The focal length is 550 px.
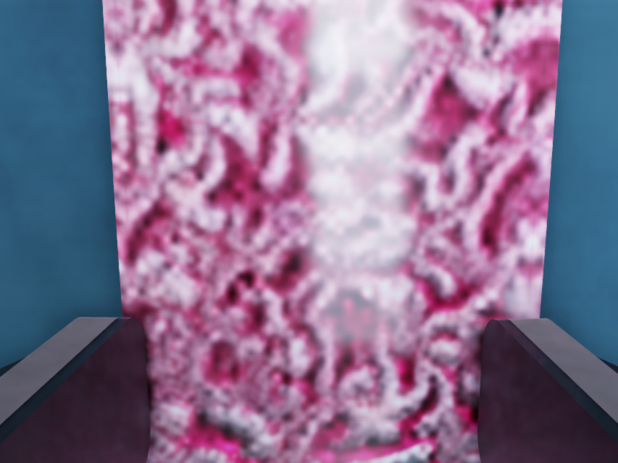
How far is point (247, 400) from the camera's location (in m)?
0.077

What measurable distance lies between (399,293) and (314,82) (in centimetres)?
3.0

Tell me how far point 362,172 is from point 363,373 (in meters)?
0.028

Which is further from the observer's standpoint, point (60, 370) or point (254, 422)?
point (254, 422)

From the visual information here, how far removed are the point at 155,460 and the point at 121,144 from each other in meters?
0.045

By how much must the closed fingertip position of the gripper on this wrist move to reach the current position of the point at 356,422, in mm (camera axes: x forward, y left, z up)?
(8, -6, -5)

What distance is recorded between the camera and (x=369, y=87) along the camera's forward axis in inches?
2.71

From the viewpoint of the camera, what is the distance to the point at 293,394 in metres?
0.077

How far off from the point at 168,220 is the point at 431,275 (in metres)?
0.035

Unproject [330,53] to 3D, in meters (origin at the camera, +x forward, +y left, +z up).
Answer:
(0.068, -0.003, 0.022)

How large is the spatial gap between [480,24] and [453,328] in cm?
3.9

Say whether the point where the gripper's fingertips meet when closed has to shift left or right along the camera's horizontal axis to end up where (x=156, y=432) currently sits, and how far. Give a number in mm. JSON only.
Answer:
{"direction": "left", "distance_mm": 22}

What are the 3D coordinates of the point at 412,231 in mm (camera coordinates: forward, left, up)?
(72, -14, 0)

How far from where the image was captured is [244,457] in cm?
7.9

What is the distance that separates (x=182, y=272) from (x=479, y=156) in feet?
0.137

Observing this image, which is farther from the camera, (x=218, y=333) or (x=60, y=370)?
(x=218, y=333)

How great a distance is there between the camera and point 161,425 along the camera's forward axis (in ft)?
0.257

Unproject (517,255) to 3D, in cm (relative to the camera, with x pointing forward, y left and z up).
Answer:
(7.2, -2.8, -0.3)

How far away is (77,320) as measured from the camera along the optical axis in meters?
0.068

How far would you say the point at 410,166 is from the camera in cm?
7.0

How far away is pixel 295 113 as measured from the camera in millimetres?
70

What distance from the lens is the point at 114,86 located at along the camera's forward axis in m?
0.070

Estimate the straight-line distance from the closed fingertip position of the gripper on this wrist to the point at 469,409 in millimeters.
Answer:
23
